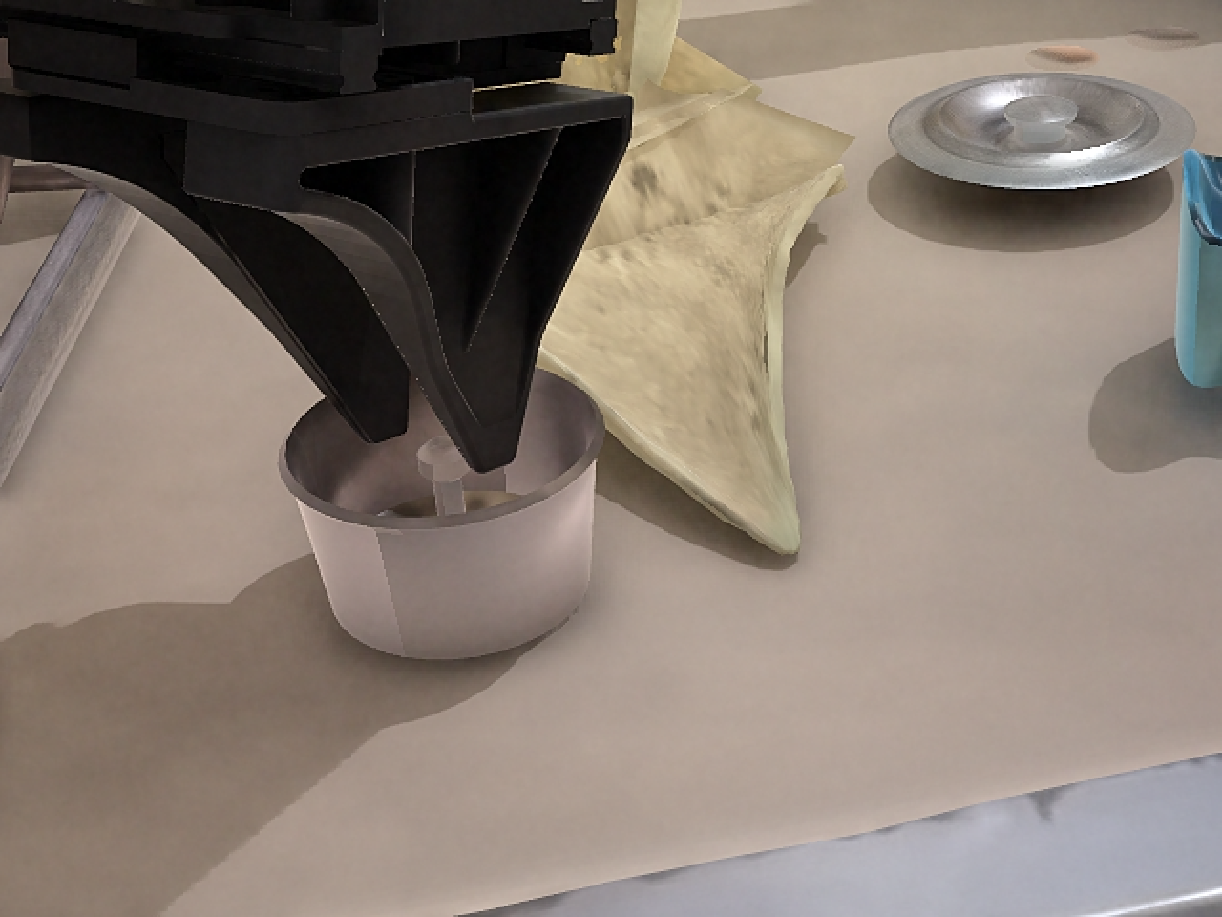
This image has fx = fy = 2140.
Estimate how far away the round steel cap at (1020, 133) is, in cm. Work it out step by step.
Actual size ≈ 8.5 cm
Opposite edges: (888, 133), (1194, 133)
Size in pixels = 1194 - 888 = 306 px
Distance = focal length * actual size / size in pixels = 2140 * 8.5 / 306 = 59.4 cm
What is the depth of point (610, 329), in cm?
54.6
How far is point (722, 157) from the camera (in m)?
0.59
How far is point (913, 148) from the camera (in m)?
0.60
